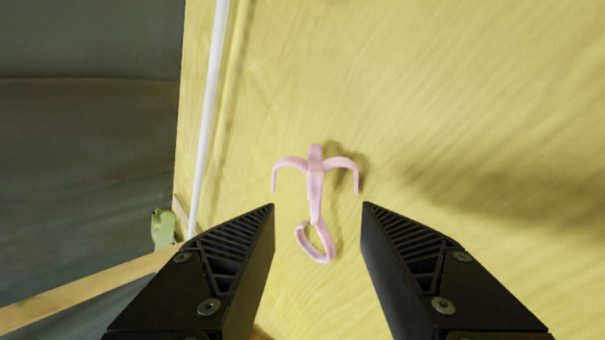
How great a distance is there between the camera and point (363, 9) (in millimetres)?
163

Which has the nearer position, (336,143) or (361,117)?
(361,117)

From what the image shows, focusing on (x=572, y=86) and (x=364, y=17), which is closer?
(x=572, y=86)

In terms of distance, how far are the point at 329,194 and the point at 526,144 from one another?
137mm

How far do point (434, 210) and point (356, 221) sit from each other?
0.064 metres

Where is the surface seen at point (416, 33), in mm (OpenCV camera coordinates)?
(68, -82, 143)

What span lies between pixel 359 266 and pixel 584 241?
5.45 inches

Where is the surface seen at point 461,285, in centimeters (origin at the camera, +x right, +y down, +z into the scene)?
(4.1, 3.0, 6.2)

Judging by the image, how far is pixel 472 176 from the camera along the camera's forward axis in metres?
0.136

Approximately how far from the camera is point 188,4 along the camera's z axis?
33.5 centimetres

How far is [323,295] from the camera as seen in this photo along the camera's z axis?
25.0 cm

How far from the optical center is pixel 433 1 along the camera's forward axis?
13.4 cm

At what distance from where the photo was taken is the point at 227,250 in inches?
3.23

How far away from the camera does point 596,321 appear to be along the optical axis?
0.363ft

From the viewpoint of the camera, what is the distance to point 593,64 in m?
0.097

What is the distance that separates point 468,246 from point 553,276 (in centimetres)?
3.7

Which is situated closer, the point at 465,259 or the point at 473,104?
the point at 465,259
